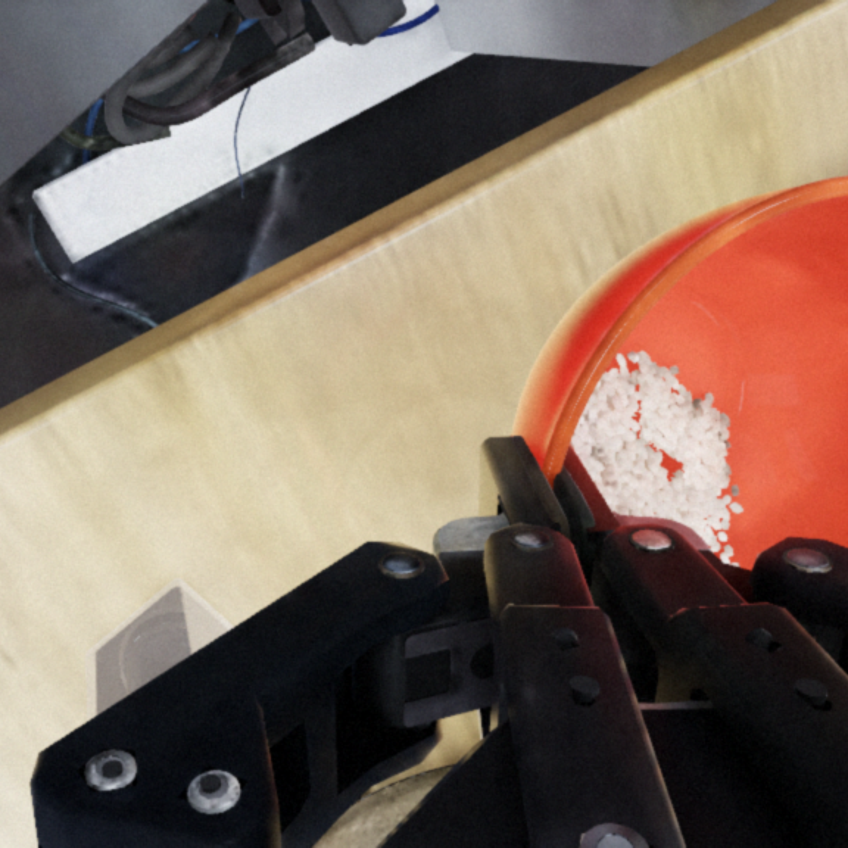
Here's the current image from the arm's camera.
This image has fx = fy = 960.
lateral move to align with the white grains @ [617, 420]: right: 2.6 cm
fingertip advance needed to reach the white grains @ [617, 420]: 3.5 cm
